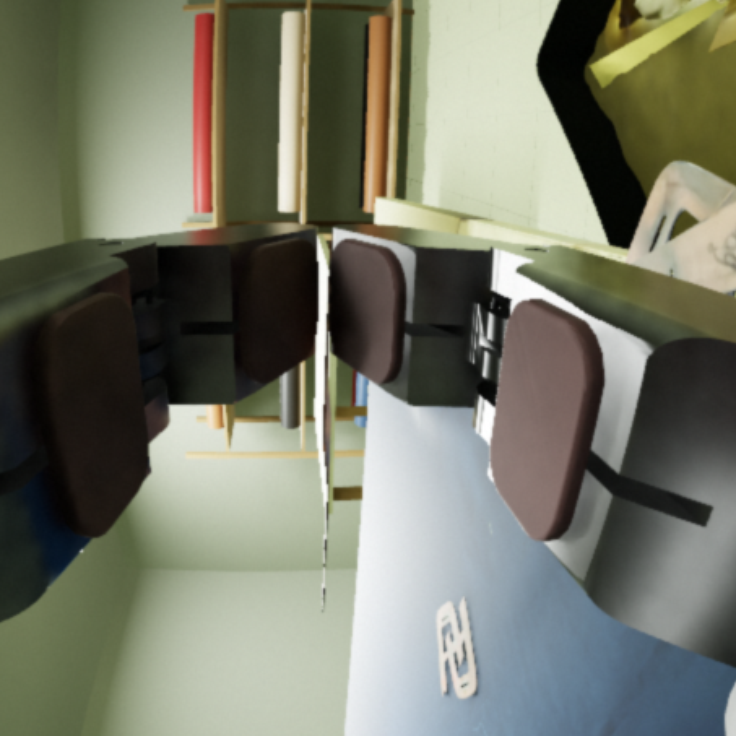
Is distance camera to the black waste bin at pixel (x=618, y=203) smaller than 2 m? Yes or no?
yes
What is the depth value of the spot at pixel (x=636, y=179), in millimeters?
Estimated at 736 mm.
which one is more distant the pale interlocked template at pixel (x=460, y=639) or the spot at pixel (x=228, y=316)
the pale interlocked template at pixel (x=460, y=639)
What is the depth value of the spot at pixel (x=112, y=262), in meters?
Approximately 0.067 m.
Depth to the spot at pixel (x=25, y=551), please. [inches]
Close to 1.9 in.
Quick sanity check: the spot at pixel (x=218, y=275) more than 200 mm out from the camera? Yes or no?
no
